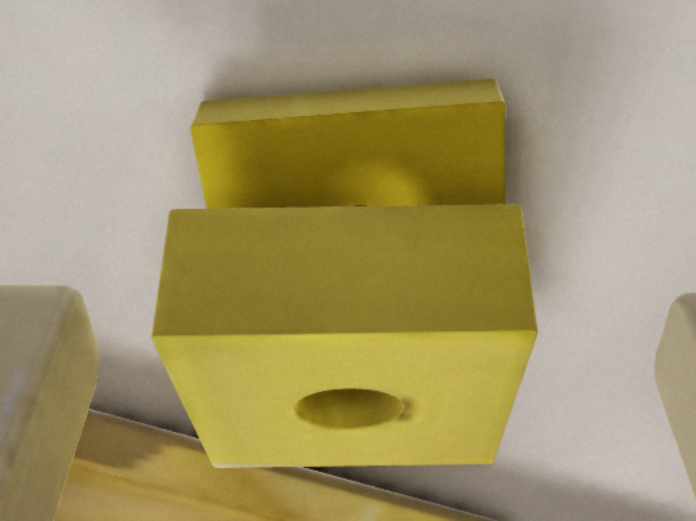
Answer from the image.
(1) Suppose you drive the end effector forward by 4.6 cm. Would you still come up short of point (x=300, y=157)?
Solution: No
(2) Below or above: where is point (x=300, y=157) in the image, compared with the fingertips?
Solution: Above
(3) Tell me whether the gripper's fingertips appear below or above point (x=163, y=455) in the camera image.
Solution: Above
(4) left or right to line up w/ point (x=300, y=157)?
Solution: Left
